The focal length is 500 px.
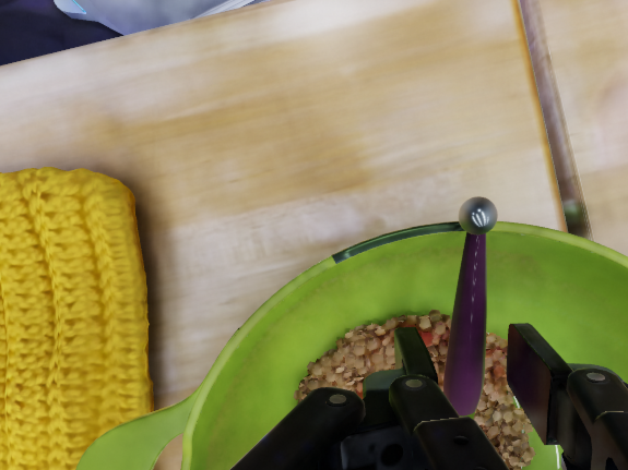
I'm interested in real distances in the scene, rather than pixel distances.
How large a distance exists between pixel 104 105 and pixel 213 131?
0.183 feet

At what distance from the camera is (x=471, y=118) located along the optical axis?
241 mm

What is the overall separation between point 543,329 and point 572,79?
0.391 feet

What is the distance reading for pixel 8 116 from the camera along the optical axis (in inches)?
10.25

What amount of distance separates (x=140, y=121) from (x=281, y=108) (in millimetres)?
70

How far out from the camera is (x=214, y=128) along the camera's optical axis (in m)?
0.251

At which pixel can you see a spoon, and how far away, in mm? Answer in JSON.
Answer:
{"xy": [460, 360], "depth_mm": 169}

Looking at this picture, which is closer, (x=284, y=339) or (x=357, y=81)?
(x=284, y=339)

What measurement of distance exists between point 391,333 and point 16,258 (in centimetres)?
17.4

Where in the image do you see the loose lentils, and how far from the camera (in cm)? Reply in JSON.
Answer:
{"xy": [334, 376], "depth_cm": 22.0}

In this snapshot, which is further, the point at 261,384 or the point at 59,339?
the point at 59,339

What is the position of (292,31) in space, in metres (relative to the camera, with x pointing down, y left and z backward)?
(-0.098, 0.010, -0.250)

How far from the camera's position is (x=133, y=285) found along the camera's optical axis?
0.233 metres

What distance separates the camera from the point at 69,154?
0.257 meters

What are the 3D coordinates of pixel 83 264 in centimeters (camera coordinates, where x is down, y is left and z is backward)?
(1.4, 10.5, -23.6)

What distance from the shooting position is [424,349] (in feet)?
0.465

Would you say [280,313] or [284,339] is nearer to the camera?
[280,313]

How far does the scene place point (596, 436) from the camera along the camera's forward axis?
3.74 inches

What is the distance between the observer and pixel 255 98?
0.250 m
